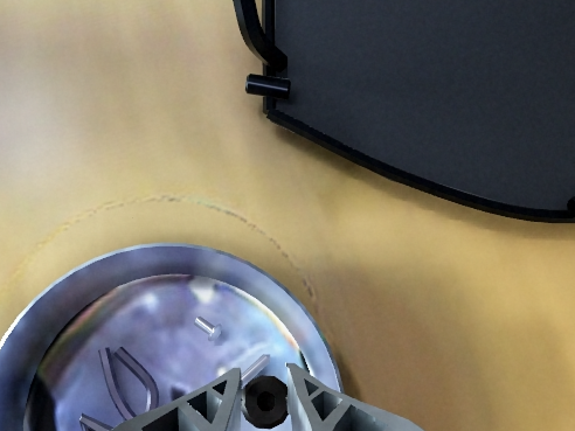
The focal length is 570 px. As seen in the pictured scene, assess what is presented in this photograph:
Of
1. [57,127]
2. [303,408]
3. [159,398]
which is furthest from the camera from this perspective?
[57,127]

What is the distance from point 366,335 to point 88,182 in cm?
9.3

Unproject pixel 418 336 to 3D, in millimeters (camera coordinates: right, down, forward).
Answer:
(37, 35, 162)

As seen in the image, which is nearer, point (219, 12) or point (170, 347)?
point (170, 347)

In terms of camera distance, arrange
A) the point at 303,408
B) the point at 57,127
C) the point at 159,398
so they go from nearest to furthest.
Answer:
the point at 303,408, the point at 159,398, the point at 57,127

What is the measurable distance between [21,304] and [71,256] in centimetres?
1.9

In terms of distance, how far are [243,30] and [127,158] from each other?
0.05 metres

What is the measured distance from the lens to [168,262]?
0.16 meters

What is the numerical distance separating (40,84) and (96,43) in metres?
0.02

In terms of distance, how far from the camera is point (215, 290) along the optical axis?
0.523 ft

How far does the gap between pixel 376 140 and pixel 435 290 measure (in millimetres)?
47

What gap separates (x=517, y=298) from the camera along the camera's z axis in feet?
0.55

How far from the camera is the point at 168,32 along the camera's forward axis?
18.3cm

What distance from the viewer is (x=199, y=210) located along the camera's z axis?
168 millimetres

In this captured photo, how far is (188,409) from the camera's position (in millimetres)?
89

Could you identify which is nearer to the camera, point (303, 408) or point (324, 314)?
point (303, 408)

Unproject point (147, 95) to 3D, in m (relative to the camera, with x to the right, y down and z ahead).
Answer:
(-0.043, -0.037, 0.177)

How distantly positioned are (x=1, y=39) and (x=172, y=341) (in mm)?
109

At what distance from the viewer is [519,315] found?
0.17 meters

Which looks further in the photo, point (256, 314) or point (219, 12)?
point (219, 12)

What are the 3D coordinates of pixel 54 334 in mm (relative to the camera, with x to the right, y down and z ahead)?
(-63, 32, 153)

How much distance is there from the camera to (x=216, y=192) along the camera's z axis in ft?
0.56

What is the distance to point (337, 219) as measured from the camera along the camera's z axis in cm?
17.0
